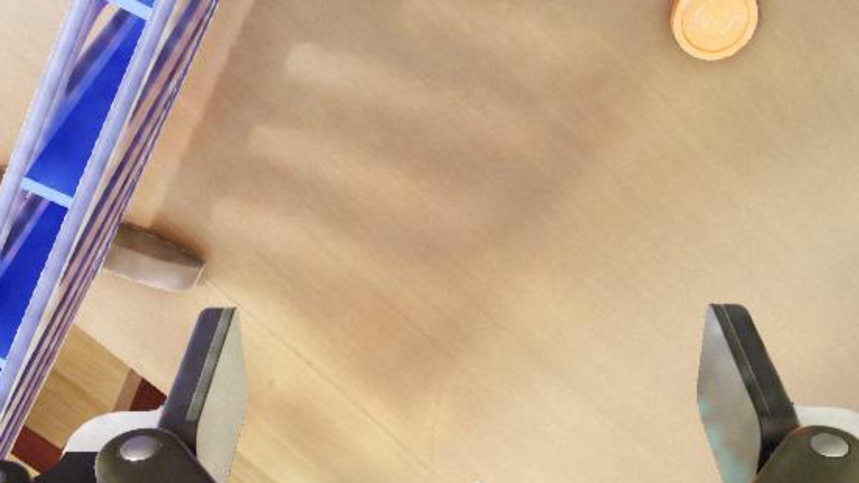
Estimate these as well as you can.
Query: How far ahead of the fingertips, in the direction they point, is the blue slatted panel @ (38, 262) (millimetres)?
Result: Roughly 21 millimetres
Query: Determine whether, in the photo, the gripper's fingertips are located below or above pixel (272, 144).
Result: Below
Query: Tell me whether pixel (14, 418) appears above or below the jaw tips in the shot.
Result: Below
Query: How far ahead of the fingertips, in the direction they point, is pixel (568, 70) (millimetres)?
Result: Roughly 234 millimetres
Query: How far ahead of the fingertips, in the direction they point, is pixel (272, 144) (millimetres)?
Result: Roughly 235 millimetres
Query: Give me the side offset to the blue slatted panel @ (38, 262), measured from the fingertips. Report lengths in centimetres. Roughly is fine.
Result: 9 centimetres left
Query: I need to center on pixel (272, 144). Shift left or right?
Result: Left
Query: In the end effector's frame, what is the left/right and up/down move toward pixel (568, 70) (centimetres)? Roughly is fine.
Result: 4 centimetres right and 3 centimetres down
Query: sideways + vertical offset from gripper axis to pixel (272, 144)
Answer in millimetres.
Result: 73 millimetres left and 60 millimetres down
